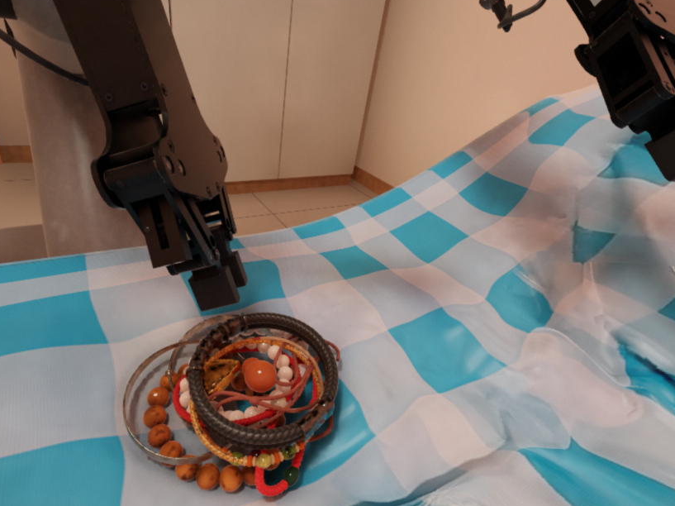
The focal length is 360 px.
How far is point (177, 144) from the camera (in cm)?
13.5
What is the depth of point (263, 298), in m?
0.25
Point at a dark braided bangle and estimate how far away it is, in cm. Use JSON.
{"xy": [291, 431], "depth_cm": 15.7}
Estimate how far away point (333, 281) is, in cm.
28.1
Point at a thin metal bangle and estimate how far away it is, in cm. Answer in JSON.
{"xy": [128, 389], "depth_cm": 17.2}
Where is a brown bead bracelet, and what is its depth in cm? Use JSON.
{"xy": [155, 434], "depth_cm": 16.4}
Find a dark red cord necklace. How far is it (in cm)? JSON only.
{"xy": [213, 387], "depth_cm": 17.1}
